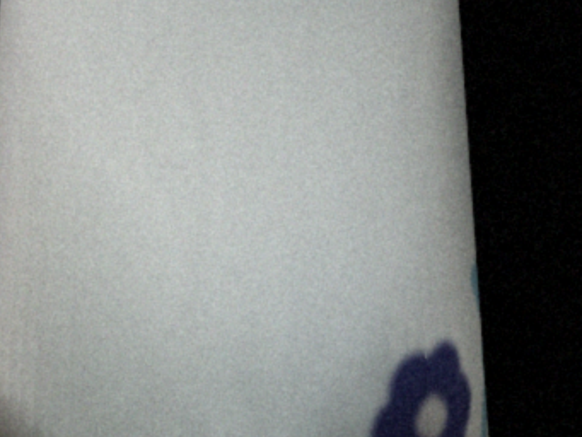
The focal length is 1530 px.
straight-line distance point (84,55) to the white paper cup near (185,60):
1cm.
the white paper cup near (185,60) camera depth:
15cm.
point (84,55) vs point (521,183) closest:
Point (84,55).
depth at point (362,314):
16cm.
point (569,142) depth value:
21cm.
point (101,156) observed depth:
16cm.
sensor-to-point (425,253) distance:
17cm.
